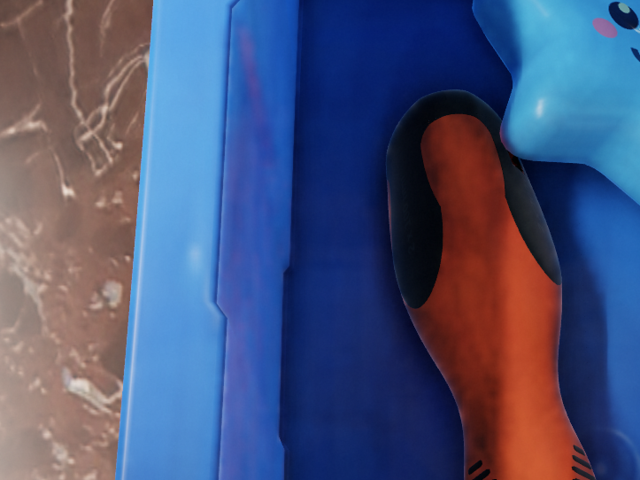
Guess how far the orange screwdriver at (489, 288) is from the lens.
Answer:
0.189 metres.
Find the distance between the blue star toy at (546, 19) and the orange screwdriver at (489, 288).
Answer:
0.055 metres.
Any idea how far the point at (620, 159) is from the point at (42, 219)?
Answer:
0.151 metres.
Work out how far the blue star toy at (546, 19) is from the camera's viewpoint.
Answer:
0.206 metres.
Tell me which of the point at (620, 159) and the point at (82, 424) sits nearer to the lens.
Answer:
The point at (620, 159).
Work out how far the point at (42, 219) is from the camera's viewpoint.
Answer:
0.281 metres.
which is nearer, the point at (307, 129) or the point at (254, 134)
Answer:
The point at (254, 134).
